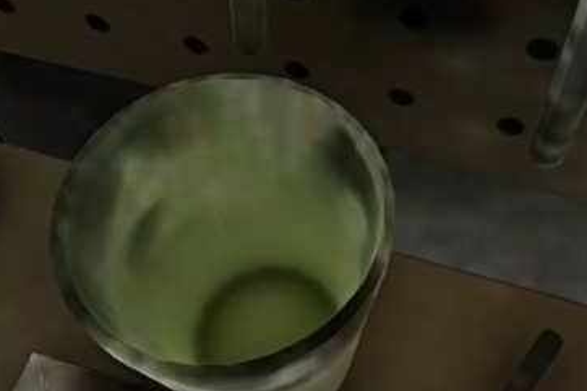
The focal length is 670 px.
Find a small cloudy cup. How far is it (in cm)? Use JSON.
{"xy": [242, 193], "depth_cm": 10.7}
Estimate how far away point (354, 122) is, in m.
0.083
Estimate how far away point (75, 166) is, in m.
0.078
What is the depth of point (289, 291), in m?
0.127
